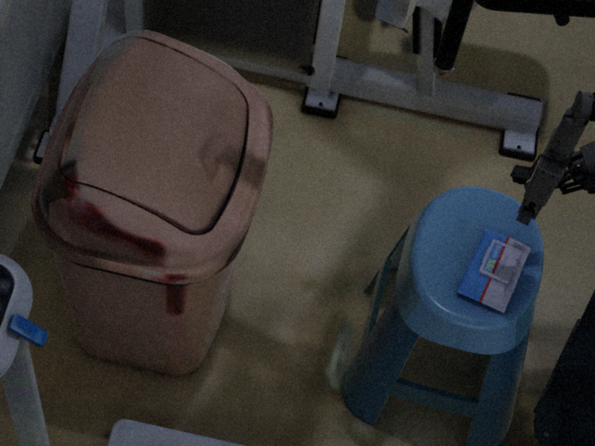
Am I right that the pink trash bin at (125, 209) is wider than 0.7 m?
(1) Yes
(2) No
2
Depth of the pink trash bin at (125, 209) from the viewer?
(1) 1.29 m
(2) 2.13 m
2
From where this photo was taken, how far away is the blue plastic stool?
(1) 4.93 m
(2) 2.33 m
2
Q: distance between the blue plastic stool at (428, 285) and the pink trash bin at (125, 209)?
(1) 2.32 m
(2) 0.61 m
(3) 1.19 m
2
